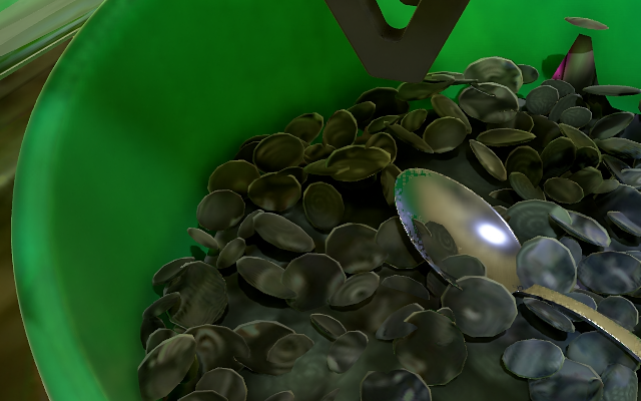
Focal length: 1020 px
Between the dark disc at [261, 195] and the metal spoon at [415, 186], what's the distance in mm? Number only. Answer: 64
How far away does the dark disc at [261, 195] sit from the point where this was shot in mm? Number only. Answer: 398
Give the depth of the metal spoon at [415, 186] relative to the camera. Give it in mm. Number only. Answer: 369
